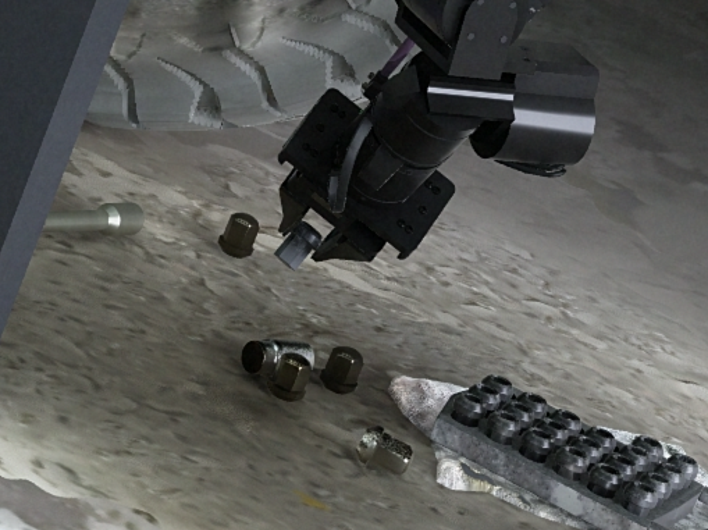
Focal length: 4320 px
range to the dark lug nut at <235, 245>: 2.89 m.
deeper object, the point at <700, 109> vs the silver socket extension bar at <128, 216>: The point at <700, 109>.
distance the point at <155, 177> to the point at <687, 451>: 0.42 m.
larger camera distance the point at <646, 91> or the point at <512, 331>: The point at <646, 91>.
